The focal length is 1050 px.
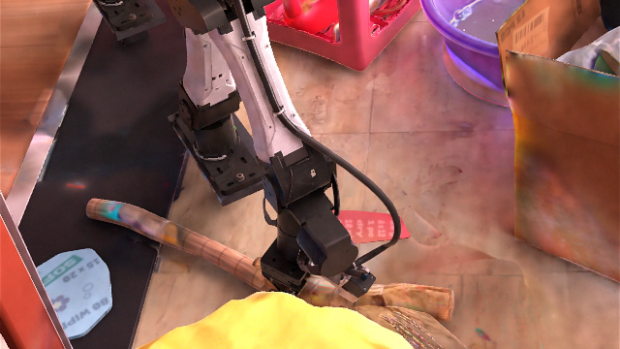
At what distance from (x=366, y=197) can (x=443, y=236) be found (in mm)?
145

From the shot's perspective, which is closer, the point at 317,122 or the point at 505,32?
the point at 505,32

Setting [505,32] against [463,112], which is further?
[463,112]

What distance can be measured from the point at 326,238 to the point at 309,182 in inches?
2.84

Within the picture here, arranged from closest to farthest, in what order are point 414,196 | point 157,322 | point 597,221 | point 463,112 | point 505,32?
1. point 505,32
2. point 597,221
3. point 157,322
4. point 414,196
5. point 463,112

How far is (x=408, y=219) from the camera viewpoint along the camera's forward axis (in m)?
1.599

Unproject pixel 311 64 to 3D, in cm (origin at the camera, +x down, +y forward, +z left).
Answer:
(-19.8, 189.3, -0.3)

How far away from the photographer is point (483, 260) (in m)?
1.525

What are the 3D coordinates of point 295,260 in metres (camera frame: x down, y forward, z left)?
(0.115, 1.411, 0.019)

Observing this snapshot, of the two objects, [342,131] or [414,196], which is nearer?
[414,196]

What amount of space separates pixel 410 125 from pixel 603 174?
45.7 cm

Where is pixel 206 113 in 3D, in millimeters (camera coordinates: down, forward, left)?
(-85, 1479, 145)

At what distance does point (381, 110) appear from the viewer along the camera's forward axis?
5.850ft

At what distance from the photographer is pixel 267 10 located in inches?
79.04

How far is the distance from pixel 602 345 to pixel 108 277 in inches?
28.05

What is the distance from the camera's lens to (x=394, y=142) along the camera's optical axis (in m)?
1.722

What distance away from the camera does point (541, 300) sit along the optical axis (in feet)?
4.797

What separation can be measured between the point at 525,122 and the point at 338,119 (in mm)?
466

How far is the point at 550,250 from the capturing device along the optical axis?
59.58 inches

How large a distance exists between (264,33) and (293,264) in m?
0.339

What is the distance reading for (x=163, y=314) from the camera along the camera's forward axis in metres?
1.527

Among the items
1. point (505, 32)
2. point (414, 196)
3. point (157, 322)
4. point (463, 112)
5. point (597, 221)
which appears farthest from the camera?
point (463, 112)

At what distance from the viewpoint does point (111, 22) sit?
1.881m
